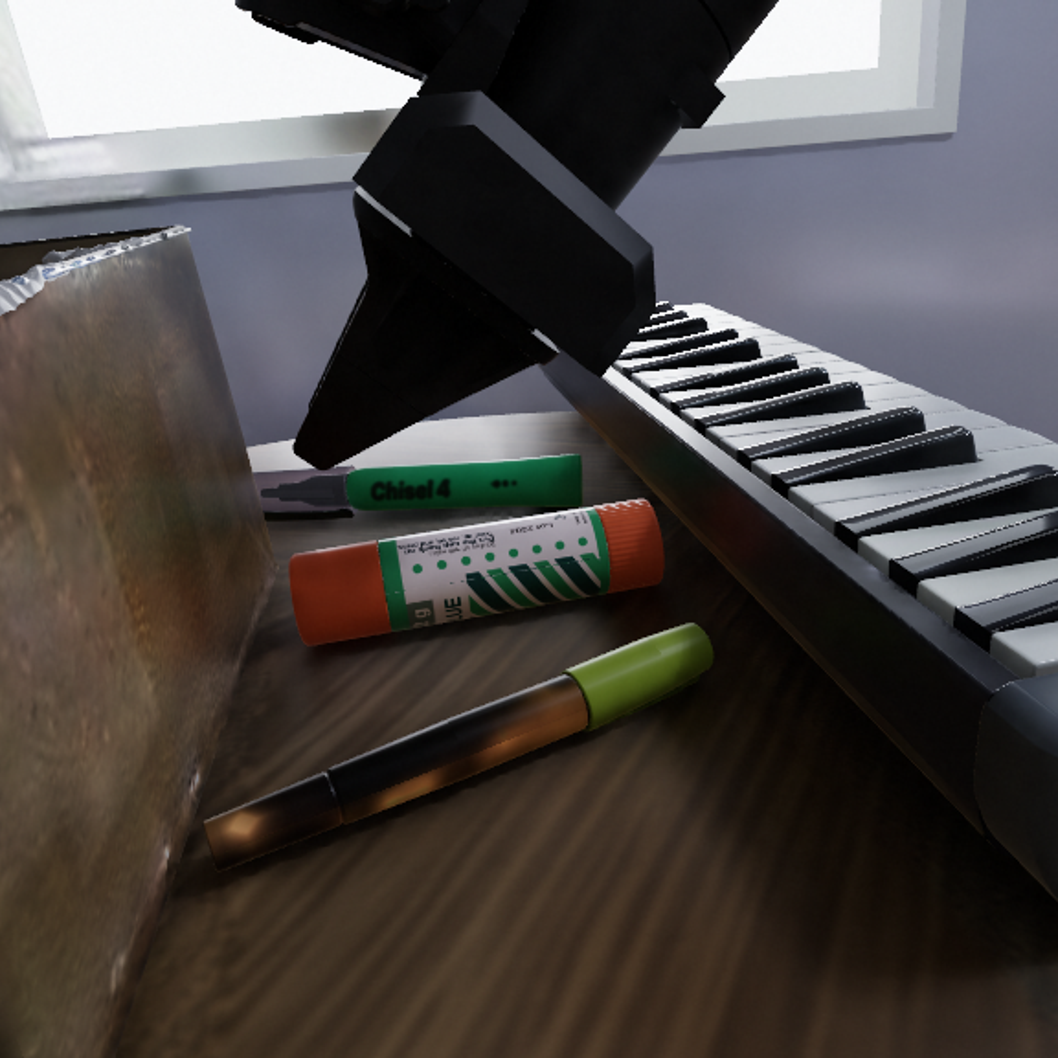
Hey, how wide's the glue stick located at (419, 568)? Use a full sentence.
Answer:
Side to side, the width of the glue stick located at (419, 568) is about 2.6 cm.
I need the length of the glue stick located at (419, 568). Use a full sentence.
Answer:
The maximum extent of the glue stick located at (419, 568) is roughly 7.7 cm.
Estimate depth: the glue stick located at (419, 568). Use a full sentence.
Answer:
The estimated depth of the glue stick located at (419, 568) from the camera is 24.4 cm.
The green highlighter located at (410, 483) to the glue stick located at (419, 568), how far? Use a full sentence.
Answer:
The vector from the green highlighter located at (410, 483) to the glue stick located at (419, 568) has a length of 9.3 cm.
